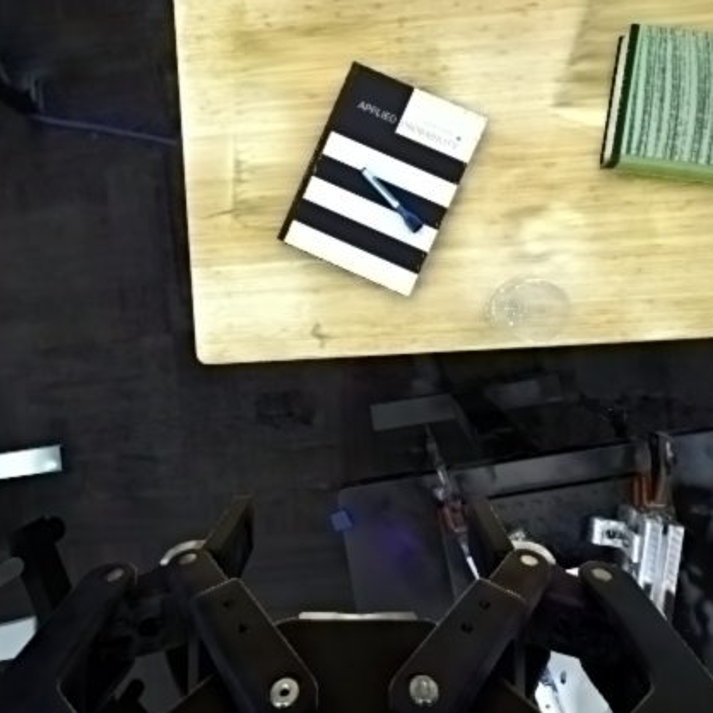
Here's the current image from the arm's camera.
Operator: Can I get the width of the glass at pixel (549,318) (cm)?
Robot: It measures about 8.4 cm.
